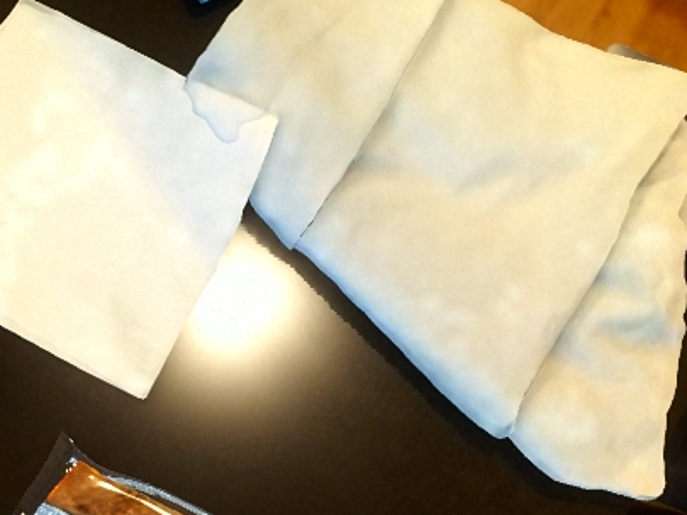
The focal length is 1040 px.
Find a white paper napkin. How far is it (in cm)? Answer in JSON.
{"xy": [102, 238], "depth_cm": 54.4}
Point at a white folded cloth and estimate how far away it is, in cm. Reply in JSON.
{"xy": [443, 209], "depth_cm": 55.5}
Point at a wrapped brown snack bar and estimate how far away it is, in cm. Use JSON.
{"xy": [75, 498], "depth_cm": 48.5}
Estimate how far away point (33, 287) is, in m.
0.53
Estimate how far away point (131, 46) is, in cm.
57.8
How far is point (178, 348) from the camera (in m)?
0.54
